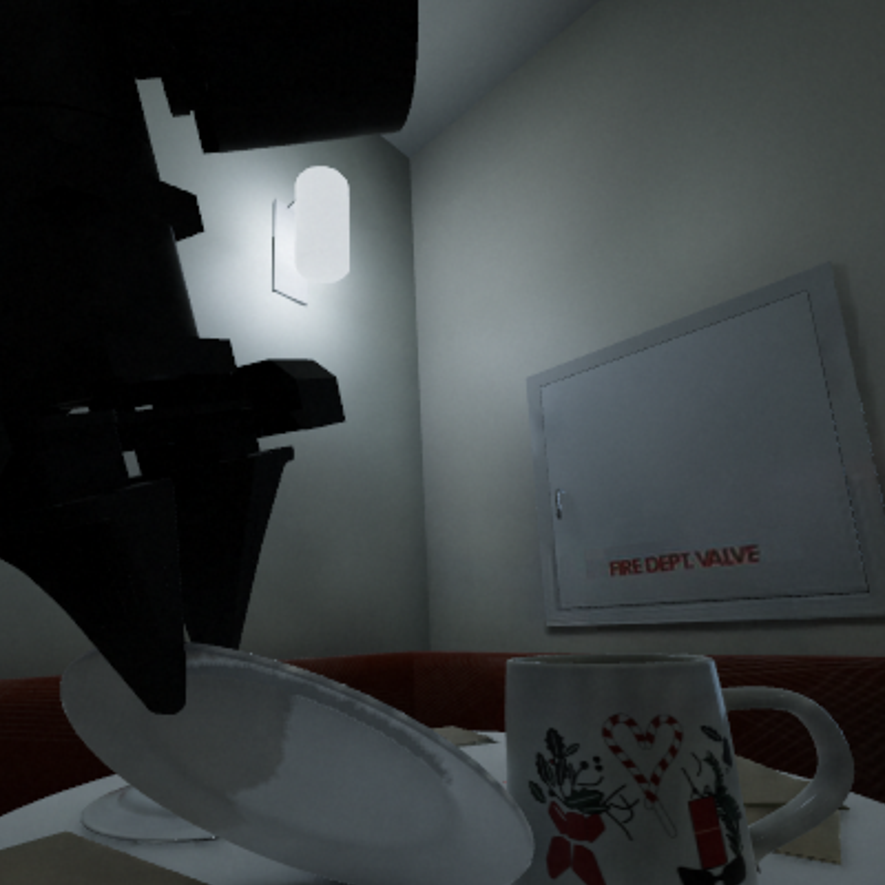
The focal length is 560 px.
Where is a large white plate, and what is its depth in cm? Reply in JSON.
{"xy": [359, 782], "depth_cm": 21.4}
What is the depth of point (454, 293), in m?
1.946
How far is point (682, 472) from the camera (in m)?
1.325
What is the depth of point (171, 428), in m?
0.177
